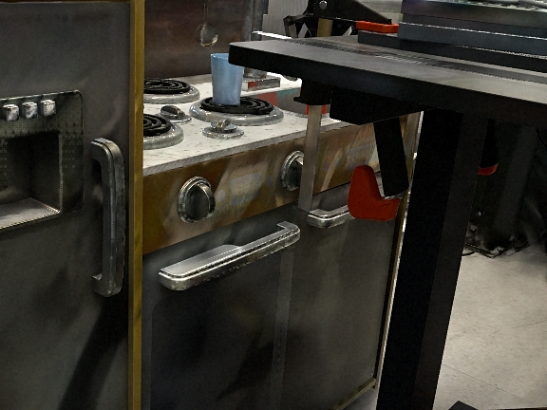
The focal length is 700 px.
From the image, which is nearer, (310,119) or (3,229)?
(3,229)

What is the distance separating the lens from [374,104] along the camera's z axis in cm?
62.6

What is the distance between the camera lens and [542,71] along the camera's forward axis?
0.61 m

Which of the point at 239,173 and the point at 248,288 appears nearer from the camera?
the point at 239,173

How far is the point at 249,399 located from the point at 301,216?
280mm

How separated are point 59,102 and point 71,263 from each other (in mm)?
166

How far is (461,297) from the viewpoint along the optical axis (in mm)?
1785

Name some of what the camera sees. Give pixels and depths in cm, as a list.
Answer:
- hanging ladle (205,33): 121.6 cm
- stove knob (223,128): 87.6 cm
- oven knob (204,207): 79.4 cm
- blue cup (226,93): 96.7 cm

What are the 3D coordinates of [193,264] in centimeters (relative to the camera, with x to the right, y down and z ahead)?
(-9.4, 7.0, 82.4)

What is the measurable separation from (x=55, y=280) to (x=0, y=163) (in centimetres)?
12.6

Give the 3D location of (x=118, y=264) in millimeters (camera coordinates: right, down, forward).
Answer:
(-156, 60, 704)

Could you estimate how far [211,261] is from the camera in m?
0.83

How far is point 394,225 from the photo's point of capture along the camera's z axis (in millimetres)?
1259

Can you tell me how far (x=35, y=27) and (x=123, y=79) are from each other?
11.1cm

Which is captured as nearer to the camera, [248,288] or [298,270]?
[248,288]

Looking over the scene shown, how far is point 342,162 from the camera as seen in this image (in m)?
1.05

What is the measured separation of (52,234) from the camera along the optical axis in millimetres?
672

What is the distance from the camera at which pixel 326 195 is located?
1052 mm
